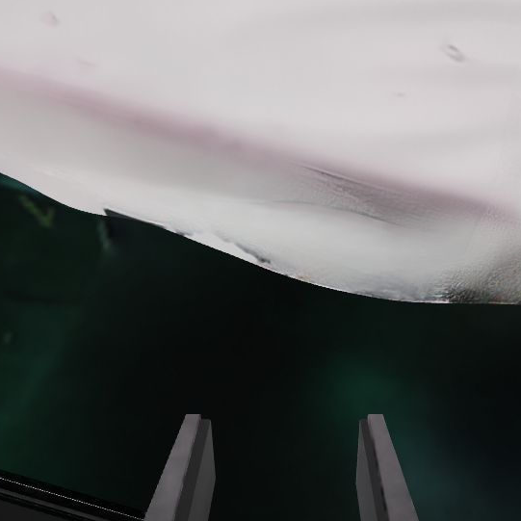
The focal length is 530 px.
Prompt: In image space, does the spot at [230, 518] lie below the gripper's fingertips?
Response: Yep

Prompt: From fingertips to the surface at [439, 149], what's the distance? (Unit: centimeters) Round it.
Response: 27 cm

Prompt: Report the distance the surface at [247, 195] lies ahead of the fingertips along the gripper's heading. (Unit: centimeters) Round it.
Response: 28 cm

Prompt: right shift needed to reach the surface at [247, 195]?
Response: Nope

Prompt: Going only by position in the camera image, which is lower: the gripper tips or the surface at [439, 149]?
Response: The gripper tips

